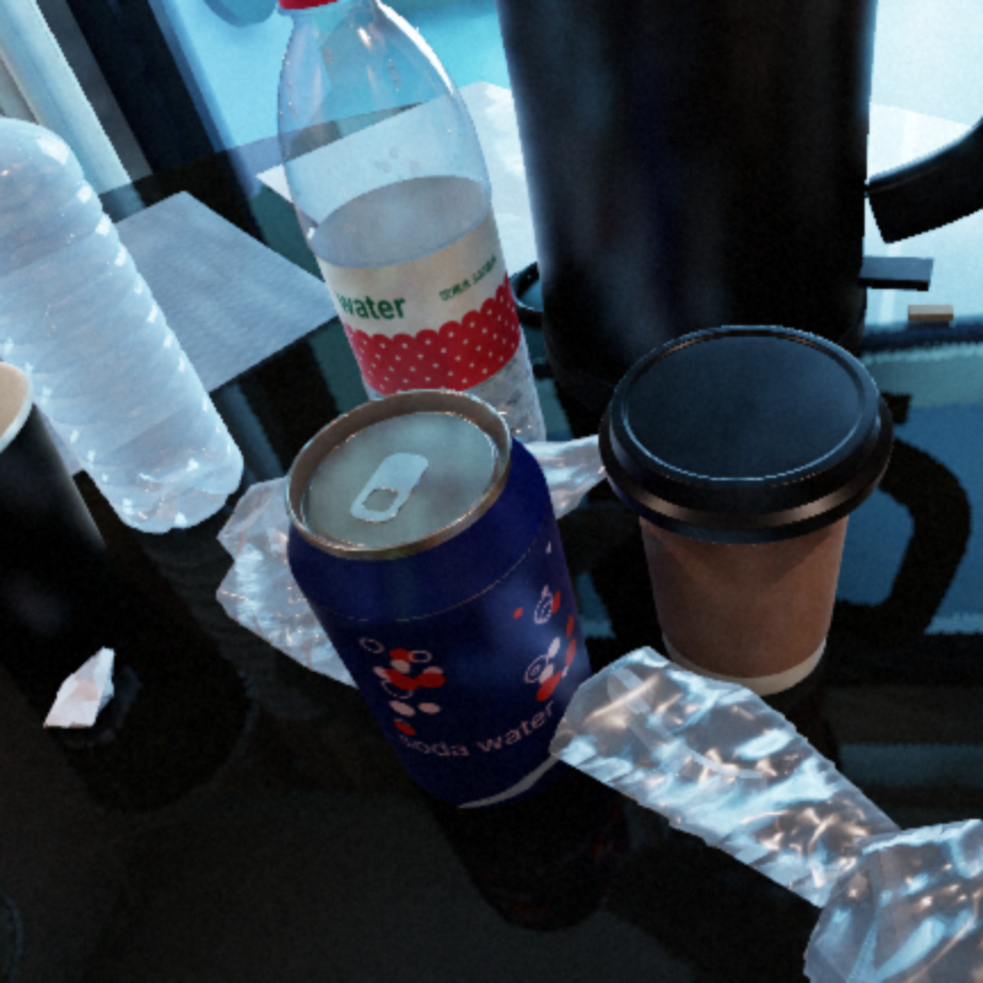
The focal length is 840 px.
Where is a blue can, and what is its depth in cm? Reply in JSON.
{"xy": [408, 597], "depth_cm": 18.1}
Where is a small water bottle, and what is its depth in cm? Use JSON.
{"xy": [183, 456], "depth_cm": 34.9}
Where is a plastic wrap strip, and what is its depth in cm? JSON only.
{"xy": [874, 922], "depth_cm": 16.4}
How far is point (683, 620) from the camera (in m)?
0.246
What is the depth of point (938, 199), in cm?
30.8
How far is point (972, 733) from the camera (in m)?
0.241
